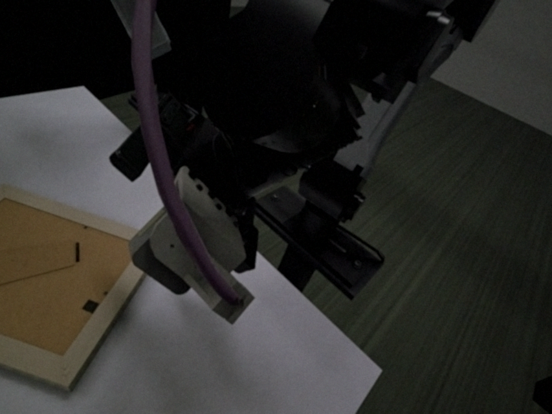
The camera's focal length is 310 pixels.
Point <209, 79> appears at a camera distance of 5.6in.
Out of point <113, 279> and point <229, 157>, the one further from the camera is point <113, 279>.
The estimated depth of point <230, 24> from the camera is 5.4in.
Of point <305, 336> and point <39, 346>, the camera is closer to point <39, 346>.
